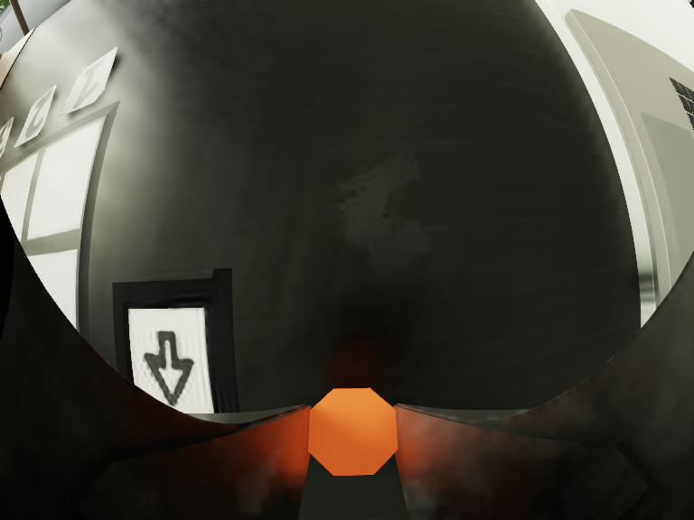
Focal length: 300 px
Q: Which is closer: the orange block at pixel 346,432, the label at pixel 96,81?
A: the orange block
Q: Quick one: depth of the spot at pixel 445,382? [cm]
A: 12.8 centimeters
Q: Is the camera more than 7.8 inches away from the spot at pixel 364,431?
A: no
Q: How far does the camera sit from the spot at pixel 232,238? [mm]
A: 141 millimeters
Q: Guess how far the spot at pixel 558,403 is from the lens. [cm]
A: 2.1 centimeters
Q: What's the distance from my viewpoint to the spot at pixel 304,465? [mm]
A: 74 millimeters
